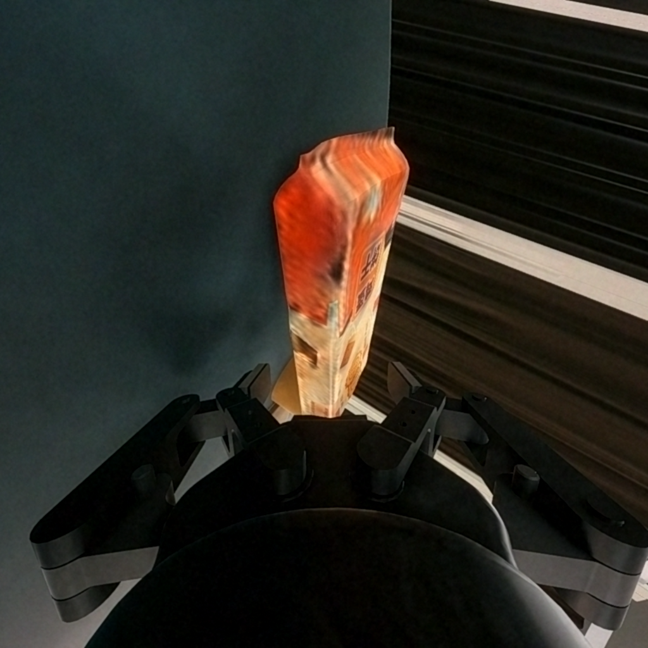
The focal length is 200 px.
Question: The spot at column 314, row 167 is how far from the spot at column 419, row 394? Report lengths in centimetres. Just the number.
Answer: 11

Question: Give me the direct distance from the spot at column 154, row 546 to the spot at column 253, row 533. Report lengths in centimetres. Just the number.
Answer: 5

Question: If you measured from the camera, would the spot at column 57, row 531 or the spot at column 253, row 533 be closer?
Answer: spot at column 253, row 533

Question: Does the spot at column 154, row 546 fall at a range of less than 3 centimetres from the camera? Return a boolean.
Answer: False

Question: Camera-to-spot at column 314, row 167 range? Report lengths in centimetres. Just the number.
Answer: 8

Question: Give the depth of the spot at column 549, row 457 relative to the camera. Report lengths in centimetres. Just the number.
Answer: 6

